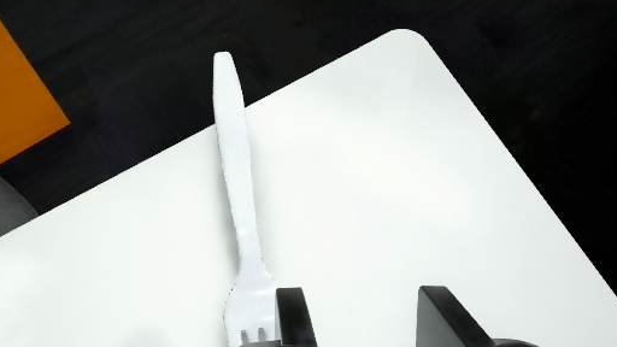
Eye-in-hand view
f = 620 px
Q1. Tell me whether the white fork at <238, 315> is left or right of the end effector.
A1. left

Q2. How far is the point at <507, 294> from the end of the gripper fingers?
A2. 9.6 cm

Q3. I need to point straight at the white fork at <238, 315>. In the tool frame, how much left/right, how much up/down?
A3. left: 3.2 cm, then down: 2.5 cm

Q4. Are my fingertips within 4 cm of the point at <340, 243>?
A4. no

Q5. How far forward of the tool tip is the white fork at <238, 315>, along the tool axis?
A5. 5.6 cm

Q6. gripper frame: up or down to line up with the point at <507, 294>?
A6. down

